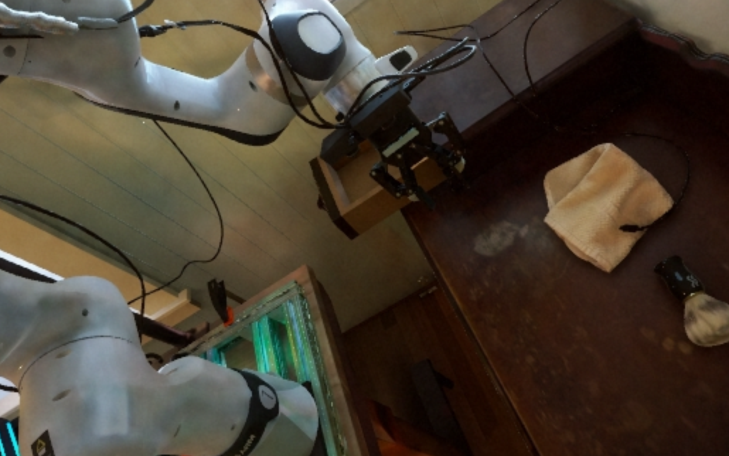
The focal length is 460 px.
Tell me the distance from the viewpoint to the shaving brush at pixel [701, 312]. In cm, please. 51.2
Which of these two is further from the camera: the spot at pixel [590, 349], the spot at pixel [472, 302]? spot at pixel [472, 302]
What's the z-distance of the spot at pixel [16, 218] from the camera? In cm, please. 104.0
